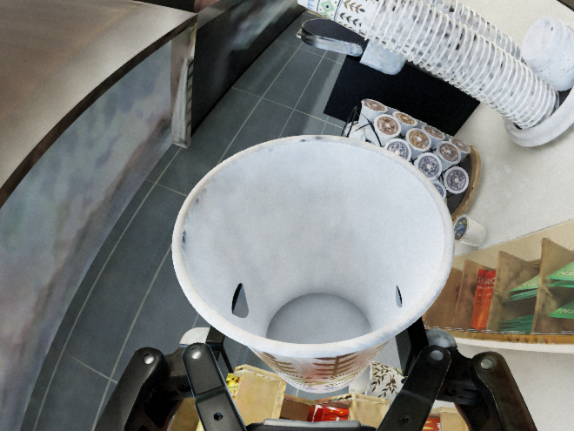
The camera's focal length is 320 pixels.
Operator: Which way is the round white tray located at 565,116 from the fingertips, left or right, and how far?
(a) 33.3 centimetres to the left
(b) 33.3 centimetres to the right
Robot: (b) 33.3 centimetres to the right
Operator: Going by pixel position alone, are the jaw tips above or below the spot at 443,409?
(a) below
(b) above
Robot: (b) above
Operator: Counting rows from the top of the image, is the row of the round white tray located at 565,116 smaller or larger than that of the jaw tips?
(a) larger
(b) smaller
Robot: (b) smaller
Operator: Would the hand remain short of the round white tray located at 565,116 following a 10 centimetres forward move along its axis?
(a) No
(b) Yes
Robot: (b) Yes
